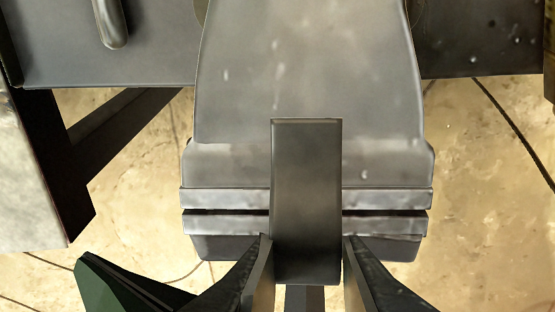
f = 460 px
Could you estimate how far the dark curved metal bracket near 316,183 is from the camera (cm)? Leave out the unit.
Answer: 14
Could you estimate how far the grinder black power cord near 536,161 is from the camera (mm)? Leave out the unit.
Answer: 493
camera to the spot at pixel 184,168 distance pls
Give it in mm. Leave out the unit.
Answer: 222
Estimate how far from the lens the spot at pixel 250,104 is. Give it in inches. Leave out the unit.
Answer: 9
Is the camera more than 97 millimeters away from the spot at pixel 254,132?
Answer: Yes.
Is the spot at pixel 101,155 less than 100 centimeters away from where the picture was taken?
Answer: Yes.
